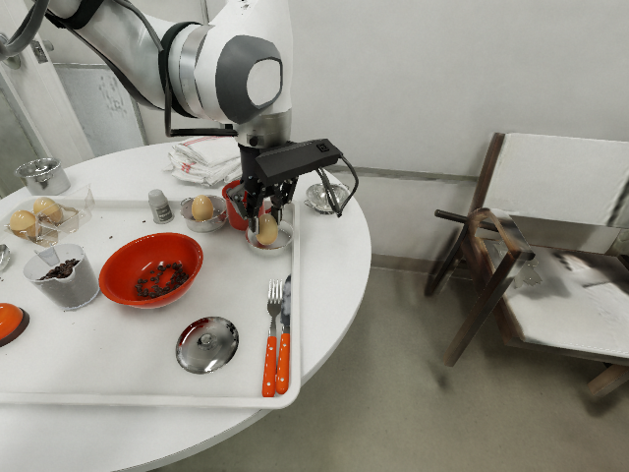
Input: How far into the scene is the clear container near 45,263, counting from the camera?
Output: Around 45.8 cm
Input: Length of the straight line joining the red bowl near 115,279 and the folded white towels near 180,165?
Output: Around 38.1 cm
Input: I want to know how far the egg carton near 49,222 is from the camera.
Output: Around 47.4 cm
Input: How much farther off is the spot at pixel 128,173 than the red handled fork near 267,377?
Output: Around 41.2 cm
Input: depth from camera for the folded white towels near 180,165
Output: Around 75.9 cm
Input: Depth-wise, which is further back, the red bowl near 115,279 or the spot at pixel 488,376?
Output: The spot at pixel 488,376
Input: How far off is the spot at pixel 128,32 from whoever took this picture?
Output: Around 29.3 cm
